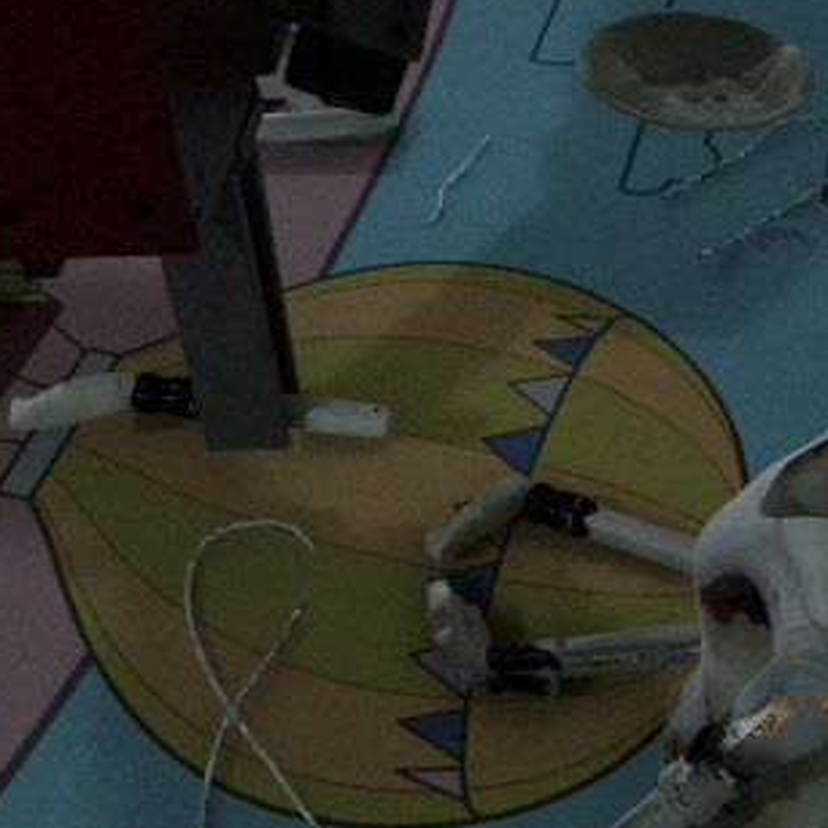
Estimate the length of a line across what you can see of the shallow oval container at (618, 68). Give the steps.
Physical size ≈ 8.0 cm
Edges: (575, 56), (814, 83)
Size in pixels = √((814 - 575)² + (83 - 56)²) = 241 px
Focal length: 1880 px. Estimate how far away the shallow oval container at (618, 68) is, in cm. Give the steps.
Distance = focal length · physical size / size in pixels = 1880 · 8.0 / 241 = 62.4 cm
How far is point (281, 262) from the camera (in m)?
0.557
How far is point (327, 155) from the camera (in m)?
0.602
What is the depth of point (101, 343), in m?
0.528
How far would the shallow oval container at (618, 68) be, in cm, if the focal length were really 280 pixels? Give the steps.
Distance = focal length · physical size / size in pixels = 280 · 8.0 / 241 = 9.3 cm
